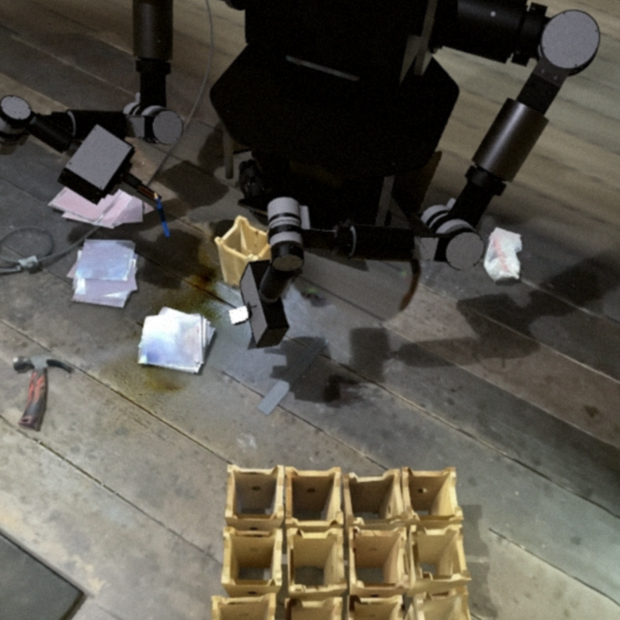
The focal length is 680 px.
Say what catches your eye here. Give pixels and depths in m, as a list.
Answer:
- crumpled white plastic bag [500, 245]: 1.737 m
- pale wooden box [447, 615]: 1.147 m
- long flat bar [270, 397]: 1.442 m

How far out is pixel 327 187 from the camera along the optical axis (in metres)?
1.631

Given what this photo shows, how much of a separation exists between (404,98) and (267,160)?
14.41 inches

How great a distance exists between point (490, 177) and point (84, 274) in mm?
936

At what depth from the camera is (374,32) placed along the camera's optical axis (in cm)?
124.6

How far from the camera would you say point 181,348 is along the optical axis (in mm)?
1481

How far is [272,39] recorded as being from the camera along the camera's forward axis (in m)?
1.341

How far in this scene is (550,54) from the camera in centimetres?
114.9

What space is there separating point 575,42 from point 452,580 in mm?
926

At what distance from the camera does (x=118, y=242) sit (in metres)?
1.644

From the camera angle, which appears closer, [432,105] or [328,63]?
[328,63]

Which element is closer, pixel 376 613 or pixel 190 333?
pixel 376 613

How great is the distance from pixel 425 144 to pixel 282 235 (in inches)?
20.20

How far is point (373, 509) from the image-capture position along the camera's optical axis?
129.4 cm

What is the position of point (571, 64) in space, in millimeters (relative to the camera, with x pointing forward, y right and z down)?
(1144, 451, -424)

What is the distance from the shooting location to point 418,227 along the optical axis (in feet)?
4.246

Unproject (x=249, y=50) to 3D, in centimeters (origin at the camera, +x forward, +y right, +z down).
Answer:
(162.5, -14.5, -62.4)

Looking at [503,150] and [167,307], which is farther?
[167,307]
